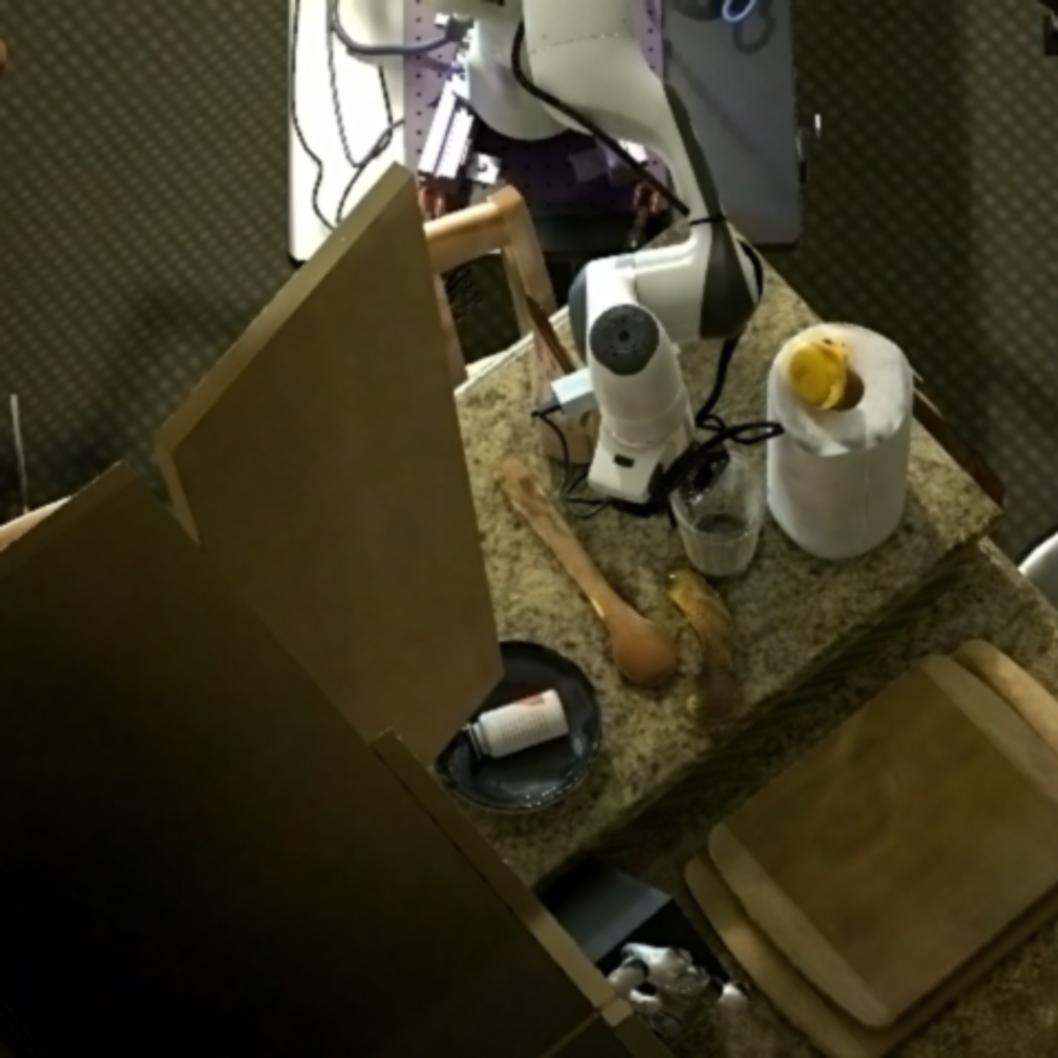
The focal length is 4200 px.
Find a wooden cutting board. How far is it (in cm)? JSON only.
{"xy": [869, 898], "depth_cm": 443.0}
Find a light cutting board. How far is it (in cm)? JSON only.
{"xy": [997, 677], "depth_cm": 453.9}
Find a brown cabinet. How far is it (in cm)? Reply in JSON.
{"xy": [419, 787], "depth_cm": 281.6}
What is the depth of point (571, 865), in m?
4.378
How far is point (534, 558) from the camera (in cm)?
449.3
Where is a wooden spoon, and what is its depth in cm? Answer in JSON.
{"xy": [640, 657], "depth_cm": 444.1}
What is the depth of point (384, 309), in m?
3.101
